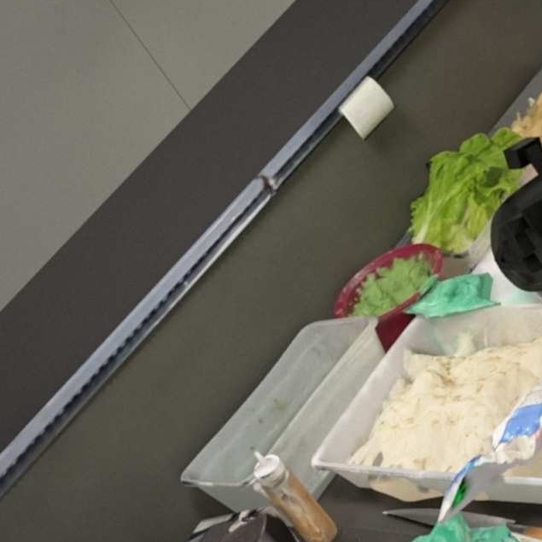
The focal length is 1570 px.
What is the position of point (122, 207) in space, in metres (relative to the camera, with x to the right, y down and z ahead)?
(-0.232, -0.099, 2.466)

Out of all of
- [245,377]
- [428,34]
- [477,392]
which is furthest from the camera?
[428,34]

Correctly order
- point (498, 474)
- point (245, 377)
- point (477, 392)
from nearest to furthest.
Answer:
point (498, 474), point (477, 392), point (245, 377)

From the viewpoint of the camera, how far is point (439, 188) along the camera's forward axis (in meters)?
2.322

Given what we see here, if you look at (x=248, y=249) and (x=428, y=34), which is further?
(x=428, y=34)

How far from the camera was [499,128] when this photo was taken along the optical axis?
2492 millimetres

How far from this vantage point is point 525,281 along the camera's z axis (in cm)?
208.7

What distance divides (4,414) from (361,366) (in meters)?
0.477

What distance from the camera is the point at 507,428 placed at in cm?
180.6

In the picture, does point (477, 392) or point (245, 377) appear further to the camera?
point (245, 377)

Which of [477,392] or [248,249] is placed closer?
[477,392]

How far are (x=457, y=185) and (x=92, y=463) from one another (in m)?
0.665

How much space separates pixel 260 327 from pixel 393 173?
343 mm

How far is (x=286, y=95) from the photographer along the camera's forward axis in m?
2.437

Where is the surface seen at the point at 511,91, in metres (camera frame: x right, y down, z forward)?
(0.392, -0.291, 2.541)

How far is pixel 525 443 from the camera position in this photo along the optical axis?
70.00 inches

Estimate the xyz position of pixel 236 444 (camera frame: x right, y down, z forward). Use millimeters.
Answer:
(-47, 235, 2143)

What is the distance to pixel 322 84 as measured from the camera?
7.814ft

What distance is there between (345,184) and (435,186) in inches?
5.36

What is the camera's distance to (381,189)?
236.0cm

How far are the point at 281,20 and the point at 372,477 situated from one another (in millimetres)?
1069

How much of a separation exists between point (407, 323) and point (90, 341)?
434 millimetres

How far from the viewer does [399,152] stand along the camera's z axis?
2.386 m
